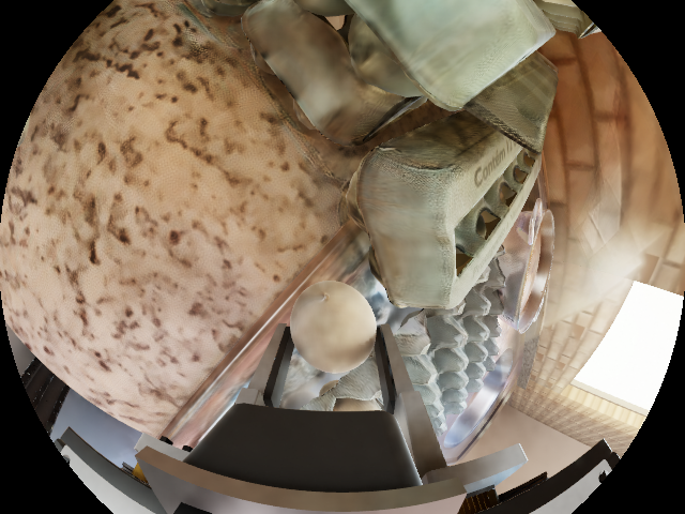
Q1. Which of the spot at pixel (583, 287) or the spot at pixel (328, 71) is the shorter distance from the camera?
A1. The spot at pixel (328, 71).

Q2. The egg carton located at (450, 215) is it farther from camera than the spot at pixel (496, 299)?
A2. No.

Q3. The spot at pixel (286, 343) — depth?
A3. 9.8 centimetres.

